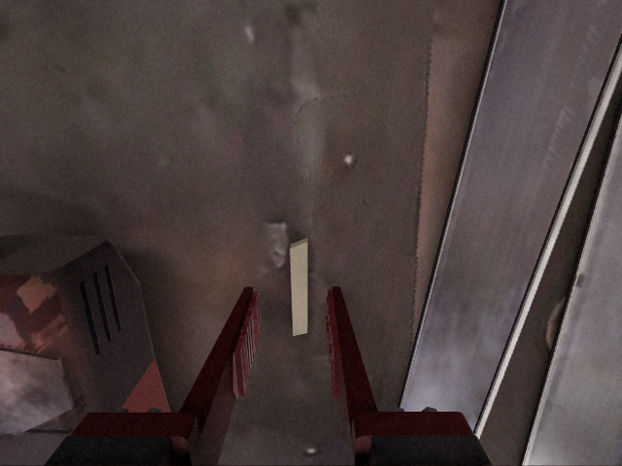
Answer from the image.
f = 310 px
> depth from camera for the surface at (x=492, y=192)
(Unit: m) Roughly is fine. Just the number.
0.13
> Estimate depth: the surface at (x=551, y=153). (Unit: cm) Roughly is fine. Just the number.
12
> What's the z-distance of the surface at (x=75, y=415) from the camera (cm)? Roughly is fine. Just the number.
12
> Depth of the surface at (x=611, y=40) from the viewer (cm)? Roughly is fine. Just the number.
10
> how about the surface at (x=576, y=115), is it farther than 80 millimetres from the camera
yes
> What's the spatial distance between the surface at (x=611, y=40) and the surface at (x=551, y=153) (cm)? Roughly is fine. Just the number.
4
